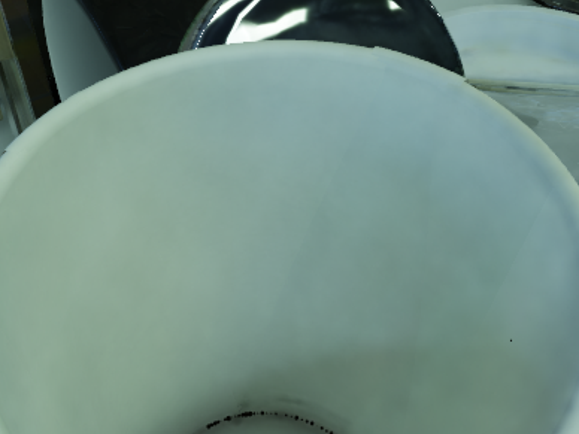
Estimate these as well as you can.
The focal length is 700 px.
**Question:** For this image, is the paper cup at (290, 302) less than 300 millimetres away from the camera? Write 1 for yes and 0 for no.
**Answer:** 1

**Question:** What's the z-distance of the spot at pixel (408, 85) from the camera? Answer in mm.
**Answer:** Approx. 109 millimetres

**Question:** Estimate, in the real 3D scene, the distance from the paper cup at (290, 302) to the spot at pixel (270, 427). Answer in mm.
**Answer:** Approx. 47 millimetres

